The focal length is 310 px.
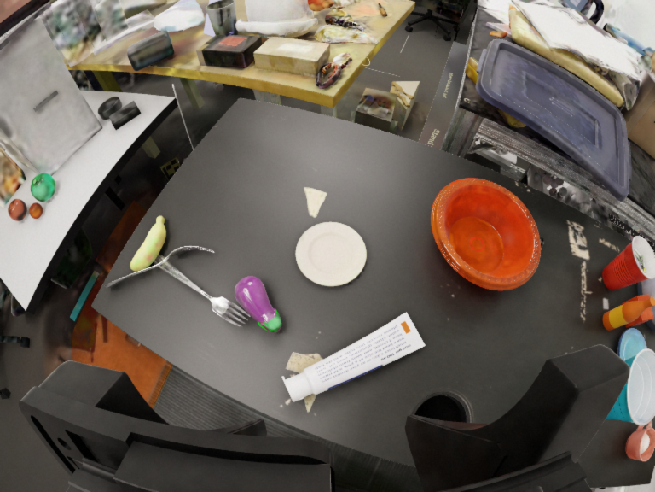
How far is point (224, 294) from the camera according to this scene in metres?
0.394

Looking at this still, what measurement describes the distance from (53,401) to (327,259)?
385mm

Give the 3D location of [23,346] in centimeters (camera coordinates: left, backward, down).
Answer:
(153.5, -94.6, 50.6)

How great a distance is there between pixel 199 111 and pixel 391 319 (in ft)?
5.961

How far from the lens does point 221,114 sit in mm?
1648

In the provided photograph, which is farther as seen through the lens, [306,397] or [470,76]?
[470,76]

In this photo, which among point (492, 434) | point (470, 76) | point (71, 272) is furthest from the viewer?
point (71, 272)

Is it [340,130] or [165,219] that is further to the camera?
[340,130]

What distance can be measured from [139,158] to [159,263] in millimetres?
1496

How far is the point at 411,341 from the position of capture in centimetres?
36.1

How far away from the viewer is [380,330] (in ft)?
1.190

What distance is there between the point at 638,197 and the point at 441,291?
1.687 feet

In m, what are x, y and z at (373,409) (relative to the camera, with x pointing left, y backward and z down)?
(-0.054, -0.329, 0.195)

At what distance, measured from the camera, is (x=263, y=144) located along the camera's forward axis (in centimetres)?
51.7

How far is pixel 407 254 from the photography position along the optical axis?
1.383 ft

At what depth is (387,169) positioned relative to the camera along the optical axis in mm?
491

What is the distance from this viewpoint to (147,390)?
95.7cm

